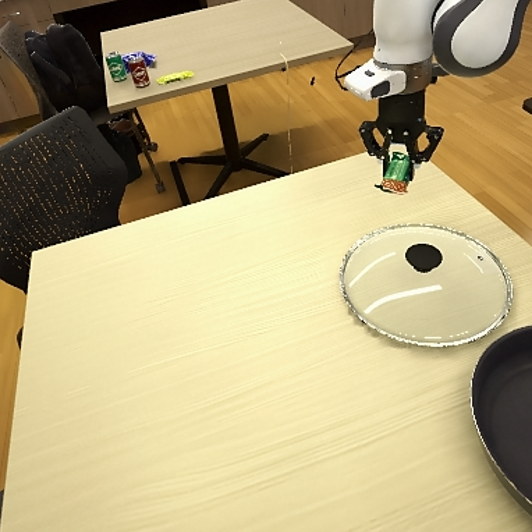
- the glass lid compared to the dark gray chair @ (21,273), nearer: the glass lid
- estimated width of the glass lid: 274 millimeters
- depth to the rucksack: 2013 millimeters
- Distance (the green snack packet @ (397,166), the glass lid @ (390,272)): 190 millimeters
